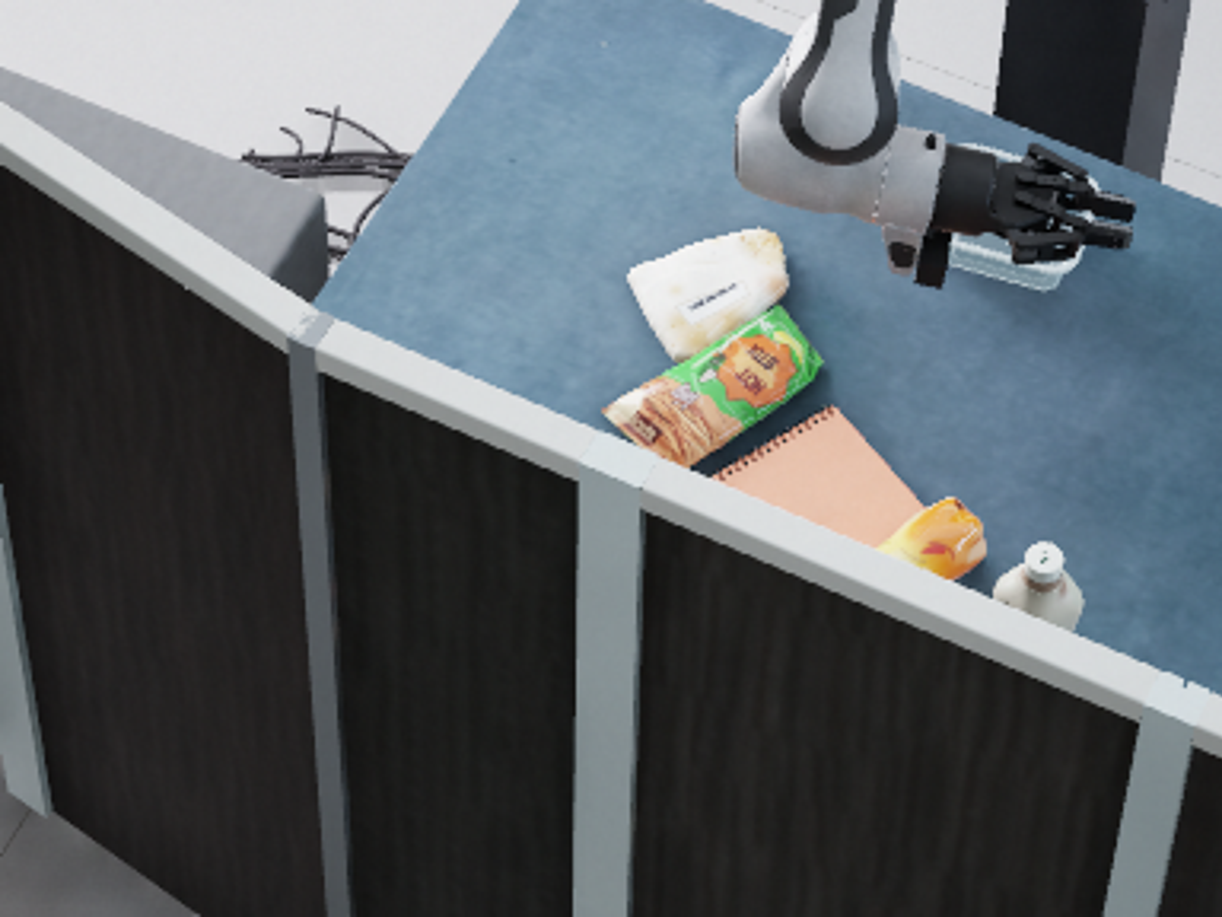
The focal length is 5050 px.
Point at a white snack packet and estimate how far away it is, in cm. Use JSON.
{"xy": [746, 265], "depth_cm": 452.0}
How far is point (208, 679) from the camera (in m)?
4.543
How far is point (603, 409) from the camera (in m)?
4.435
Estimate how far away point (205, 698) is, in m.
4.578
